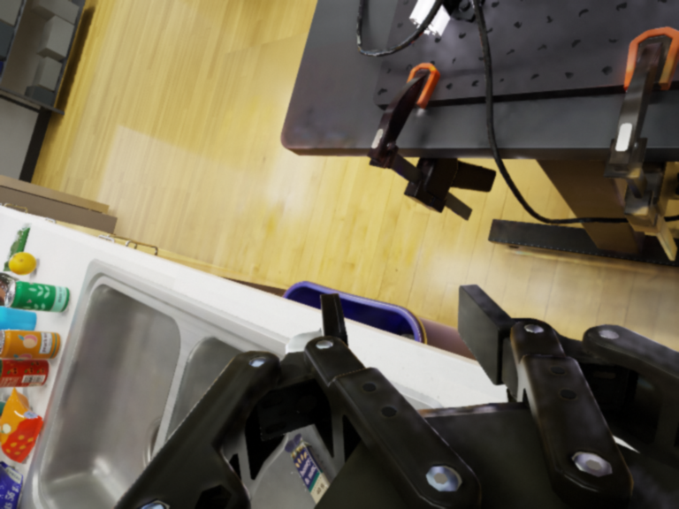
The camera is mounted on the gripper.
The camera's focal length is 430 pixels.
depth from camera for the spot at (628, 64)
Approximately 30.1 centimetres.

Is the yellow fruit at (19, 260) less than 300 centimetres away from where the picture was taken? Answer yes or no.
Yes.

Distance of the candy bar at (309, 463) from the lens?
Approximately 58.8 centimetres.

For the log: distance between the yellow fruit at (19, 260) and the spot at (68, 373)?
Approximately 38.9 centimetres.

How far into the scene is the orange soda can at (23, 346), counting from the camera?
Approximately 85.8 centimetres.

